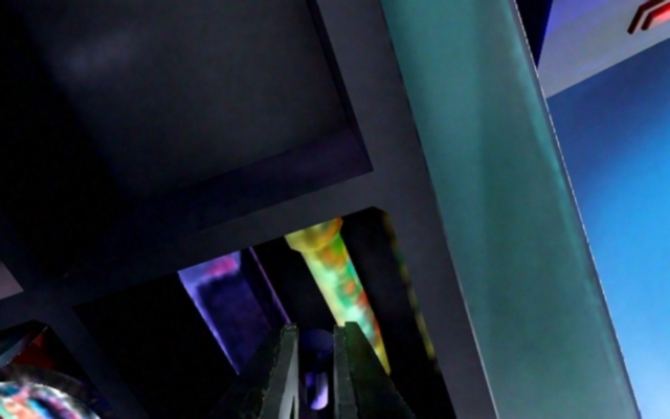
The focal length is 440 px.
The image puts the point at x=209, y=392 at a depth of 0.113 metres.
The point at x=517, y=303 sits 0.116 metres from the camera.
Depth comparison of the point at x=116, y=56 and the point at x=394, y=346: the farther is the point at x=394, y=346.
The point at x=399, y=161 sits 0.070 metres from the camera.
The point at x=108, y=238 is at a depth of 0.086 metres.
